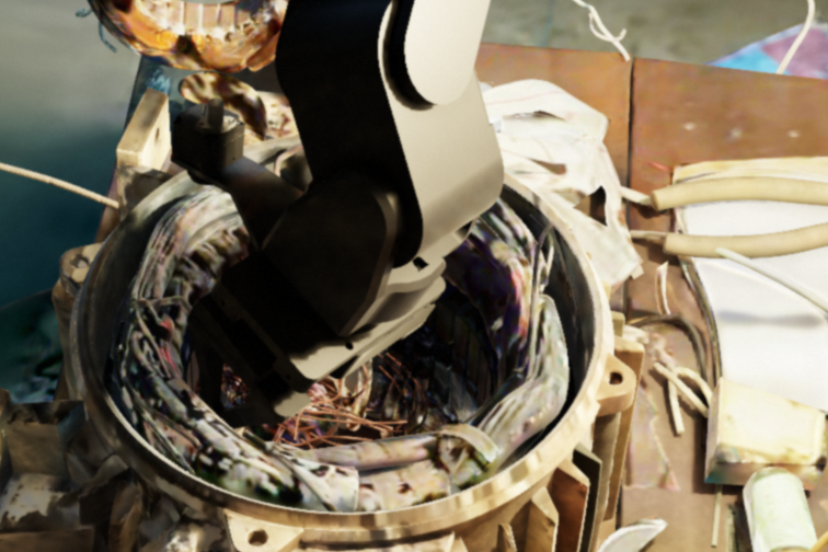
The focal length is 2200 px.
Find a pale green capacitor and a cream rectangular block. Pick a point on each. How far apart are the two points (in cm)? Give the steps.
Pale green capacitor: at (790, 544), depth ≈ 110.3 cm
Cream rectangular block: at (770, 435), depth ≈ 115.5 cm
Gap across the image ≈ 5.4 cm
Depth gap = 115.5 − 110.3 = 5.2 cm
Total distance = √(gap across the image² + depth gap²) = √(5.4² + 5.2²) = 7.5 cm
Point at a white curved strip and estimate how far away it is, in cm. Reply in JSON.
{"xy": [623, 541], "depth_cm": 112.0}
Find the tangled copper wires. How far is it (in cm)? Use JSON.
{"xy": [296, 434], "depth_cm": 105.1}
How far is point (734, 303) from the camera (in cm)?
124.2
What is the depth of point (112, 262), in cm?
106.3
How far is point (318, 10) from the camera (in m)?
0.924
